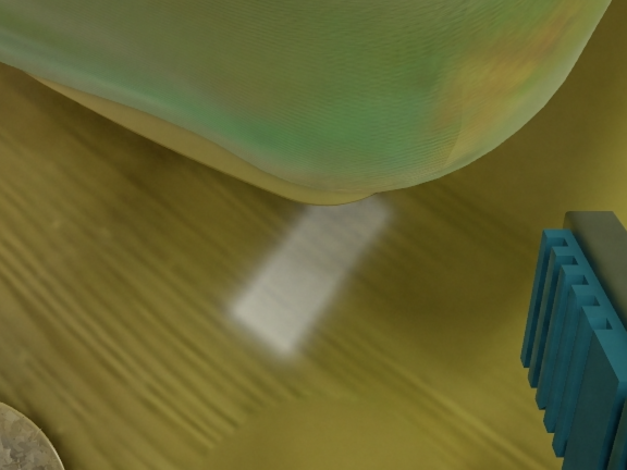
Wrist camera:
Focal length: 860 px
Could you estimate how far pixel (398, 292) is from the camera? Tell me briefly. Answer: Around 12.3 inches.
Tell me how far into the scene pixel (134, 285) sits, measured from the camera. Tell me briefly. Answer: The depth is 12.6 inches.
For the log: distance between pixel (26, 9) and pixel (249, 291)? Tell me briefly. Answer: Around 8.1 inches, point to point.
